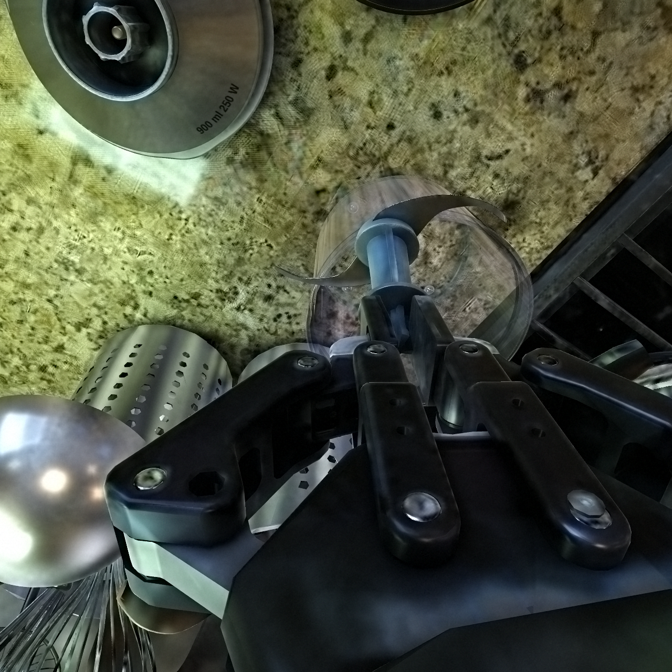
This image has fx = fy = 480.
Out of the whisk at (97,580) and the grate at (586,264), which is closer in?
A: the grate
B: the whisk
B: the whisk
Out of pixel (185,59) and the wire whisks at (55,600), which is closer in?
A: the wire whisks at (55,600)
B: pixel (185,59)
B: pixel (185,59)
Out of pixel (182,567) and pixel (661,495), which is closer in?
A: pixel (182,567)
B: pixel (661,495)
A: pixel (182,567)
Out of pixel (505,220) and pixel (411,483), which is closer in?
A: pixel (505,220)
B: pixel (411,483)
B: pixel (411,483)
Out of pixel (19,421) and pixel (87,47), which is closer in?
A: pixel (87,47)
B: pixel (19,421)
B: pixel (19,421)
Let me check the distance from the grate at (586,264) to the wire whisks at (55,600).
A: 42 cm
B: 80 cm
A: 42 cm
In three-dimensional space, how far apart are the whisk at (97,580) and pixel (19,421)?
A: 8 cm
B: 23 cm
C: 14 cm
C: 14 cm
